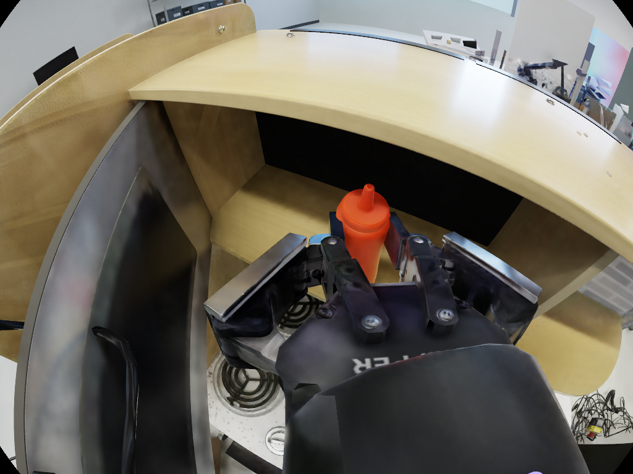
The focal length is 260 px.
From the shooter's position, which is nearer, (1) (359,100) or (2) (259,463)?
(1) (359,100)

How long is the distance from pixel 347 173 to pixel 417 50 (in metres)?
0.157

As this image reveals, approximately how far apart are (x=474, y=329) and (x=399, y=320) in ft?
0.088

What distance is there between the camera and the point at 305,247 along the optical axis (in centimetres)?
12.3

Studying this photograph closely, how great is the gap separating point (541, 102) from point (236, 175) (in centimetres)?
31.5

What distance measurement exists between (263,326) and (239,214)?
23.1cm

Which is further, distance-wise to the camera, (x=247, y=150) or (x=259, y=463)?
(x=259, y=463)

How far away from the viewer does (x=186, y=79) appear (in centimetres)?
12.7

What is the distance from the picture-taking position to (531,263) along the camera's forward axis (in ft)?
0.467

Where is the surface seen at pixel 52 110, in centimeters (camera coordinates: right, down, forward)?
(-16.8, -8.1, 9.0)

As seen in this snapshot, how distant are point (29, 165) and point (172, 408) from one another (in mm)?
185

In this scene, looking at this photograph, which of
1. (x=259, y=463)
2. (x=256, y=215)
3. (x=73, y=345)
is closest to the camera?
(x=73, y=345)

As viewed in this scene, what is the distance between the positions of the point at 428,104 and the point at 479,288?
0.275 feet

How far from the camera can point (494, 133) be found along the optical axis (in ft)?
0.266

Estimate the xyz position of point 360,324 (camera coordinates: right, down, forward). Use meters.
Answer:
(0.013, 0.026, 0.073)

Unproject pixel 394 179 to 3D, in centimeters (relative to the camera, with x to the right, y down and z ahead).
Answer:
(8.1, -6.0, 26.2)

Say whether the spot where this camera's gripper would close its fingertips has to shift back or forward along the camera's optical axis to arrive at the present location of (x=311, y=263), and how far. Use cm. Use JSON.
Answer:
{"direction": "back", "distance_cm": 4.6}

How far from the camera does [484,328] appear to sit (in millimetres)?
73

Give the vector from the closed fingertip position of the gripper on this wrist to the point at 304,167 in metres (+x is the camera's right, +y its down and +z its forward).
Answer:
(-0.045, -0.077, 0.146)

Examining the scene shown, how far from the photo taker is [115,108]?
136mm

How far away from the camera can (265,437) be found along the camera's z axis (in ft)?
1.088

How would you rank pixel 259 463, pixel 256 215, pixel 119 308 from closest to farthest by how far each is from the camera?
pixel 119 308 → pixel 256 215 → pixel 259 463

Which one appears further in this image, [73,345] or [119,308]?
[119,308]

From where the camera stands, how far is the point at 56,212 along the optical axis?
0.120 metres

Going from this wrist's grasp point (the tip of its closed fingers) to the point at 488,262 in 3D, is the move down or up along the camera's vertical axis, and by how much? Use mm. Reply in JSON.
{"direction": "down", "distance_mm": 21}

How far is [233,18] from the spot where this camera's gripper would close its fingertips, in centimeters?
23.1

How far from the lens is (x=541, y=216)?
14.6cm
